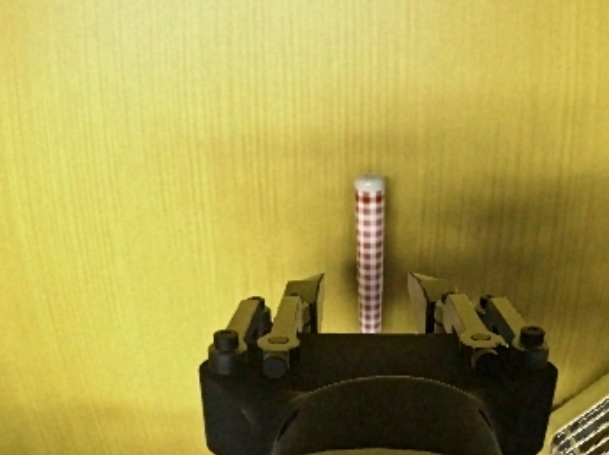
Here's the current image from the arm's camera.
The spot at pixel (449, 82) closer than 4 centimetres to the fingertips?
no
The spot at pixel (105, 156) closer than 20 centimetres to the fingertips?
yes
